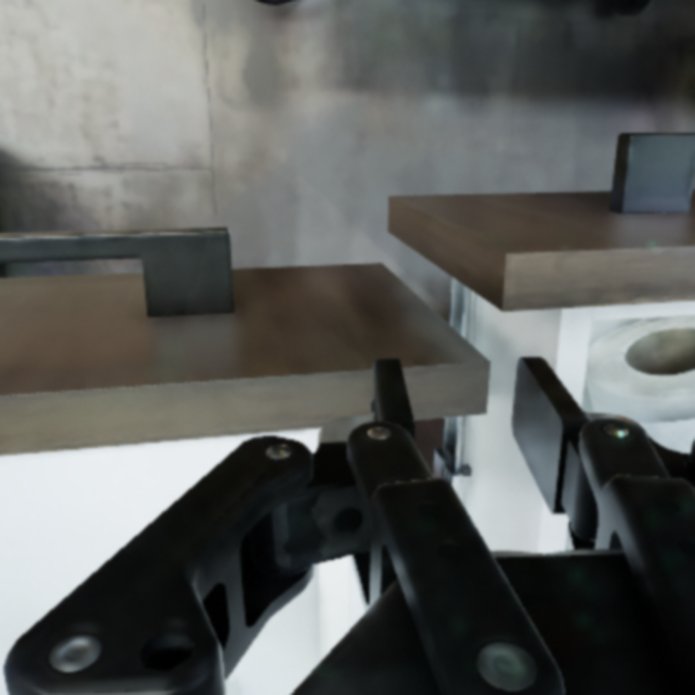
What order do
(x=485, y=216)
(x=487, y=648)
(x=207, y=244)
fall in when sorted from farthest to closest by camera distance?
(x=485, y=216) → (x=207, y=244) → (x=487, y=648)

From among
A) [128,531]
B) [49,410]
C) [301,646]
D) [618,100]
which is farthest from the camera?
[618,100]

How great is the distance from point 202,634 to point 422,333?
17.8 centimetres

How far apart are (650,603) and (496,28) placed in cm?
103.3

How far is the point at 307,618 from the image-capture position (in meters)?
0.376

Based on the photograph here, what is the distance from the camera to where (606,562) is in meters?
0.094

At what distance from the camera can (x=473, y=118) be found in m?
1.005

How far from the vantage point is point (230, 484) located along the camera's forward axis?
108mm

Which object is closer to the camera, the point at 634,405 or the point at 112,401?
the point at 112,401

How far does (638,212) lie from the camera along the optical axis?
0.288 metres

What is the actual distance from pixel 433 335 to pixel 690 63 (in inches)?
41.15

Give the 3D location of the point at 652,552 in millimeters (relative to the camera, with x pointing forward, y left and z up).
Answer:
(86, -39, -26)

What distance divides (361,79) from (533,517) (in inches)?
32.34

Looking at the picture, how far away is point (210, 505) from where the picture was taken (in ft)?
0.339

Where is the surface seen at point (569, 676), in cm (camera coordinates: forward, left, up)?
(7.6, -2.5, -3.7)

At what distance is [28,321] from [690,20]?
111.9 centimetres

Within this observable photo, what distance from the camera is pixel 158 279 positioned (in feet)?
0.859

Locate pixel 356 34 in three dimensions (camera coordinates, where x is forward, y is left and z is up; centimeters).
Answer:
(93.4, -1.3, 44.8)

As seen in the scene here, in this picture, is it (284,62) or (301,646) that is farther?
(284,62)

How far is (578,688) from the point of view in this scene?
0.075 meters

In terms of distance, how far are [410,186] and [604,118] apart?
1.095 feet

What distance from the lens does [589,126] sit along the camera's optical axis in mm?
1043
